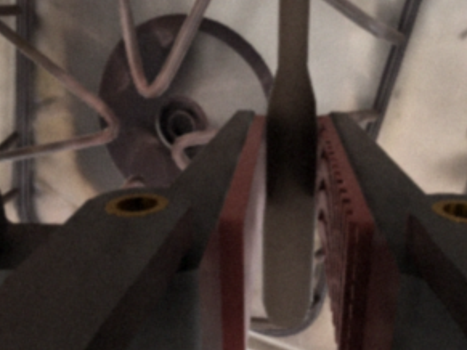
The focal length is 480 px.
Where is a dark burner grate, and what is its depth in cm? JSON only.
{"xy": [20, 153], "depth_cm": 25.8}
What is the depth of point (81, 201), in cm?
30.8
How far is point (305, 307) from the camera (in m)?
0.14
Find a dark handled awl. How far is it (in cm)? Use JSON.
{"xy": [288, 297], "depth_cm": 13.4}
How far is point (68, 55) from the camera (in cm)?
27.5
